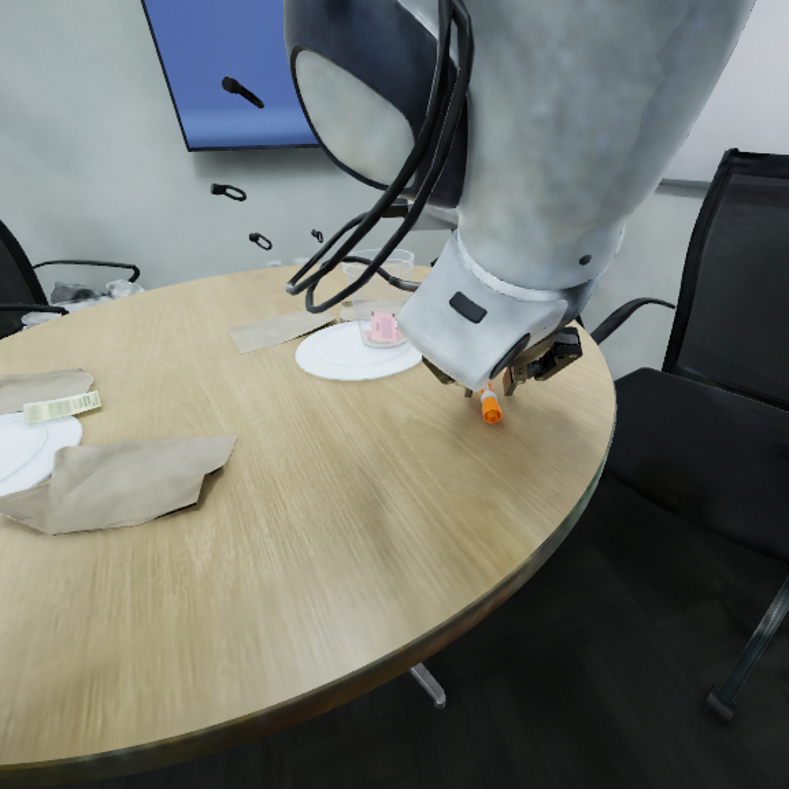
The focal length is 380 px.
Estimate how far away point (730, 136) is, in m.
0.975
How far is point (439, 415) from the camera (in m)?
0.400
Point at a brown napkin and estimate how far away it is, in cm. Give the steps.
Position in the image: (282, 328)
Opposite edges: (234, 341), (335, 316)
Apparent size = √((335 − 234)² + (341 − 316)²) = 104 px
True size ≈ 15.6 cm
Depth = focal length × true size ÷ apparent size = 380 × 15.6 ÷ 104 = 57.0 cm
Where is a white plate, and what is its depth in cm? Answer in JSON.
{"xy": [21, 454], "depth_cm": 35.3}
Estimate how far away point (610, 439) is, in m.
0.362
